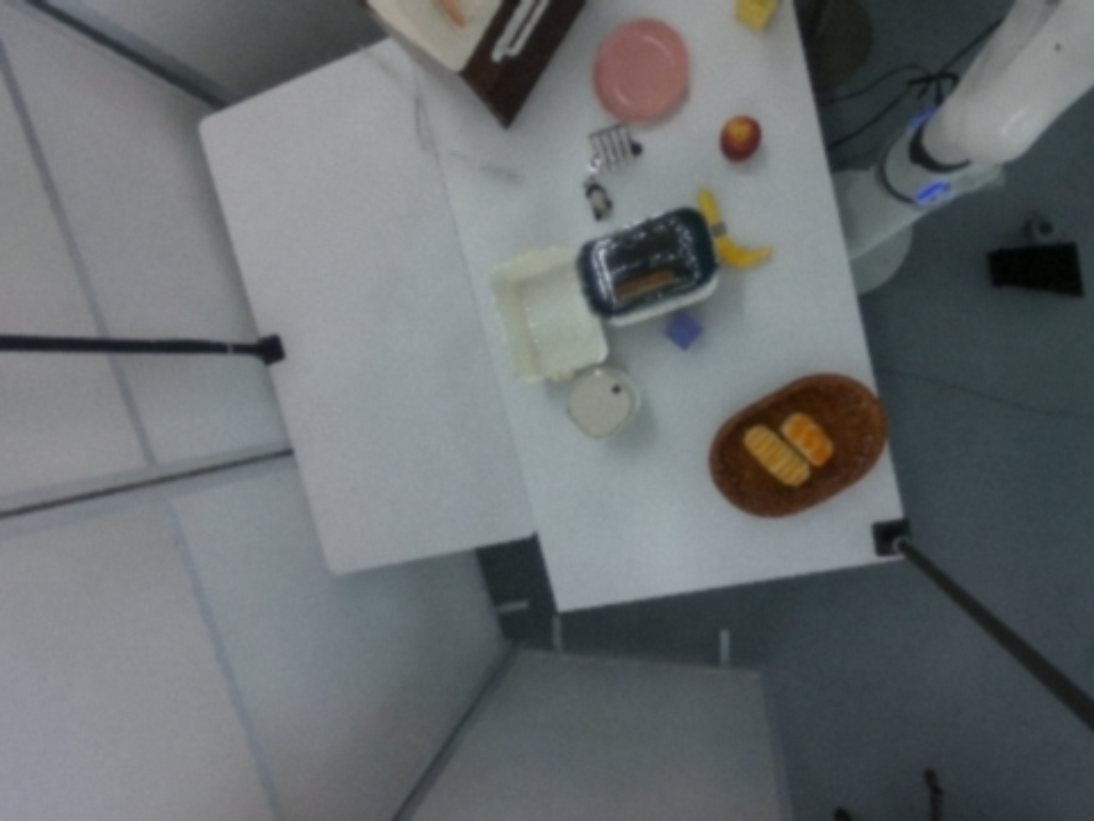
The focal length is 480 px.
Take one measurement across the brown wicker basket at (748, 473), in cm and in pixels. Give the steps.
Real size ≈ 35.8 cm
Opposite edges: (716, 487), (881, 404)
Size in the image = √((881 − 716)² + (487 − 404)²) = 185 px
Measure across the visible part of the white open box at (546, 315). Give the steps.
Real size ≈ 26.4 cm
Opposite edges: (525, 251), (567, 378)
Size in the image = √((567 − 525)² + (378 − 251)²) = 134 px
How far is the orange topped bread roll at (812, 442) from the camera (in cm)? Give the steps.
Real size ≈ 11.1 cm
Opposite edges: (788, 418), (828, 458)
Size in the image = √((828 − 788)² + (458 − 418)²) = 57 px
Depth = focal length × real size ÷ size in the image = 480 × 11.1 ÷ 57 = 93.5 cm
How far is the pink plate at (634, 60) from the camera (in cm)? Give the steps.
Real size ≈ 19.6 cm
Opposite edges: (592, 70), (687, 70)
Size in the image = 687 − 592 = 95 px
Depth = focal length × real size ÷ size in the image = 480 × 19.6 ÷ 95 = 99.0 cm
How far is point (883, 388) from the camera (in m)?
1.683
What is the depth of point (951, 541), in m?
1.696
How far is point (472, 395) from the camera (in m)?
1.140
